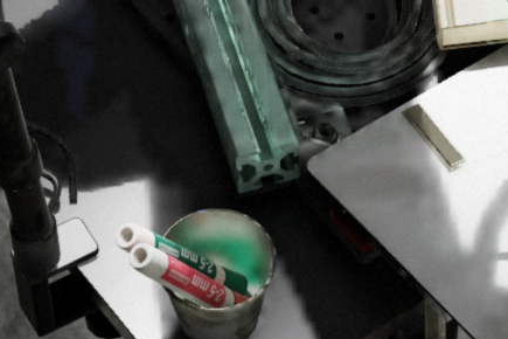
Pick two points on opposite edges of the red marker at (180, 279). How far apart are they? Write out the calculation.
Physical size ≈ 1.7 cm
Edges: (174, 292), (188, 266)
Size in pixels = √((188 - 174)² + (292 - 266)²) = 30 px
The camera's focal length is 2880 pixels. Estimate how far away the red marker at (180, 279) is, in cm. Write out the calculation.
Depth = focal length × physical size / size in pixels = 2880 × 1.7 / 30 = 163.2 cm
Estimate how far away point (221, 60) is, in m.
1.76
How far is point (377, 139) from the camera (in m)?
1.74
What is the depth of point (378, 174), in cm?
172.4
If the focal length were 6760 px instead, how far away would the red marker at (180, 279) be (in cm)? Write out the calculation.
Depth = focal length × physical size / size in pixels = 6760 × 1.7 / 30 = 383.1 cm
